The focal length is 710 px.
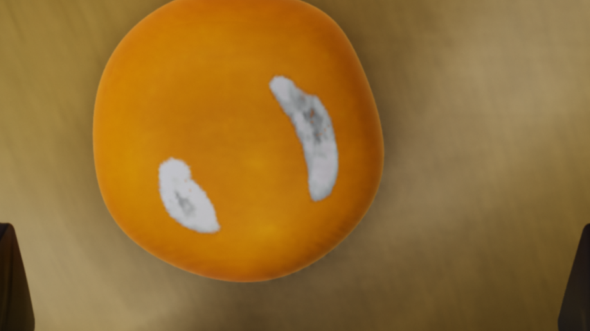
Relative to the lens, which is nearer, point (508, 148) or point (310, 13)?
point (310, 13)

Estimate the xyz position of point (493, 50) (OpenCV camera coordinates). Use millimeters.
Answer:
(60, -35, 218)

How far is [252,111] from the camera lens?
0.161 m

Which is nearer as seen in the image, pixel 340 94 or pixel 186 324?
pixel 340 94

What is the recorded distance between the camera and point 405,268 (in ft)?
0.760

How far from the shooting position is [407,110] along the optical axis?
0.220 metres

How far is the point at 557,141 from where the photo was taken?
225 mm

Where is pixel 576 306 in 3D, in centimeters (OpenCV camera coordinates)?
(4.3, 2.2, 10.9)

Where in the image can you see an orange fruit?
(247, 143)

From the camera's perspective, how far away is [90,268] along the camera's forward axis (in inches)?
8.87

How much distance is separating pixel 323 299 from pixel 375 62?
78 mm

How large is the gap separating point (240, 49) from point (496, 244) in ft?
0.385

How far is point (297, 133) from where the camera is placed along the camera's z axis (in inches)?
6.44

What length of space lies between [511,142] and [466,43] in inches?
1.36

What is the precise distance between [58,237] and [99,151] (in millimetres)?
64

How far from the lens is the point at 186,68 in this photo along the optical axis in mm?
159

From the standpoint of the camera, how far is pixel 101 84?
0.568 feet
